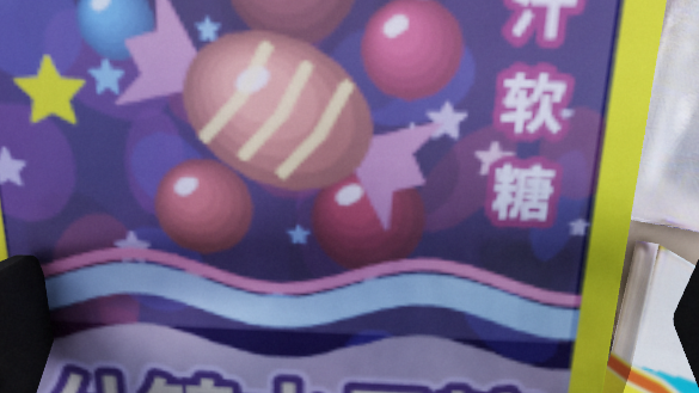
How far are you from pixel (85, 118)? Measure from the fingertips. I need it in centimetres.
Around 4.8 cm, I'd say.

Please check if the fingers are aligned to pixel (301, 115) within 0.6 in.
No.

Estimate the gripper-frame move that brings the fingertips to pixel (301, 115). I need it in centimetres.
Go 1.0 cm left, 2.7 cm up and 0.5 cm forward.

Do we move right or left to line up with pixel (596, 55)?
Right for pixel (596, 55).

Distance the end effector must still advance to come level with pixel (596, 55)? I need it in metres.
Approximately 0.006 m.

